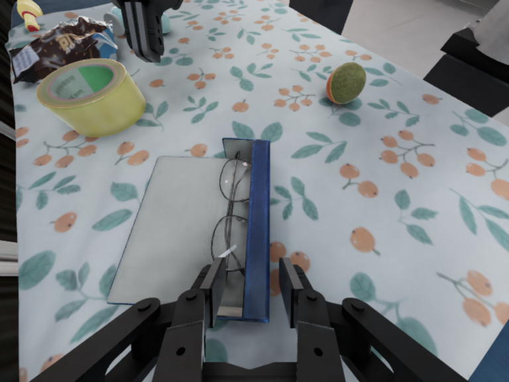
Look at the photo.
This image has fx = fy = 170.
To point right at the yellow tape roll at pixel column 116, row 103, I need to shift 17.4 centimetres to the left and 16.0 centimetres up.
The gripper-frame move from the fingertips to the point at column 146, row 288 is 9.5 centimetres to the left, 3.2 centimetres down and 2.9 centimetres forward.
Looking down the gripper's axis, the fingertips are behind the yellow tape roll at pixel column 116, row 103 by 10.9 centimetres.
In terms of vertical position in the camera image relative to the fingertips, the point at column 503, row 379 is further down.
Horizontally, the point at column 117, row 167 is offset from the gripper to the left.
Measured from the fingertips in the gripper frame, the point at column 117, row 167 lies 16.8 centimetres to the left, 7.9 centimetres up and 9.7 centimetres forward.
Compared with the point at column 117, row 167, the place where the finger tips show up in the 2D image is lower.
